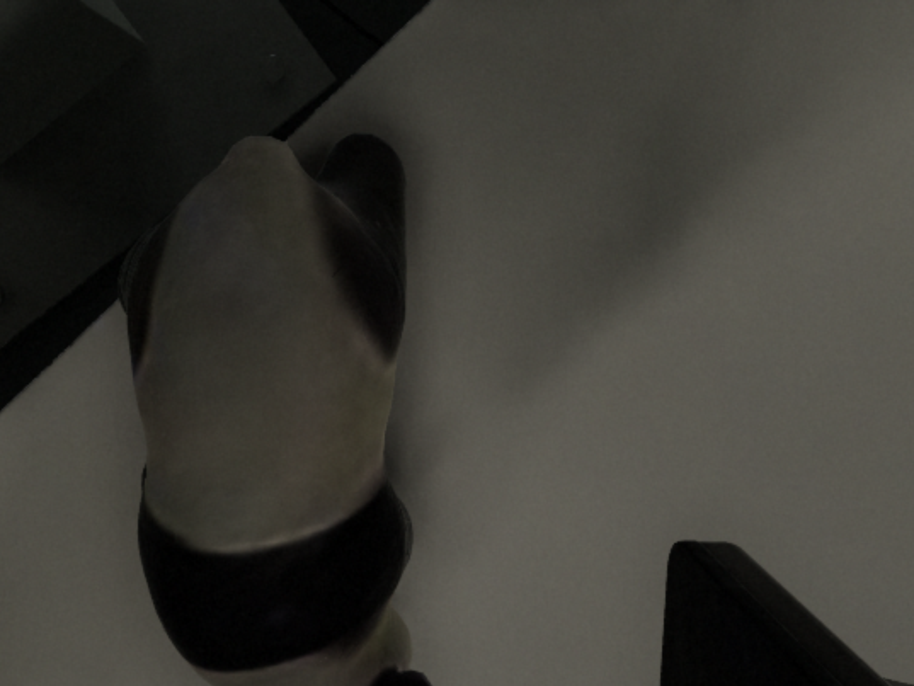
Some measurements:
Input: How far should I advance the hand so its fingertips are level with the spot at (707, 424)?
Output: 47 millimeters.
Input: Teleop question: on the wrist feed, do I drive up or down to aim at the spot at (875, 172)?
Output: Up.
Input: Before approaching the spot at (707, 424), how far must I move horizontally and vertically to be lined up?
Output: Right 58 millimeters, up 9 millimeters.
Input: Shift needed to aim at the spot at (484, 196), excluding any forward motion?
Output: Right 23 millimeters, up 44 millimeters.
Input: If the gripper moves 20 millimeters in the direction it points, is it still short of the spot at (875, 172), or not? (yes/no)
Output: Yes.
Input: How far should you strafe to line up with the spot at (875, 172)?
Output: Right 80 millimeters.
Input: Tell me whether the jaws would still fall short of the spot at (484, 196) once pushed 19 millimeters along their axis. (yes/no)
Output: Yes.
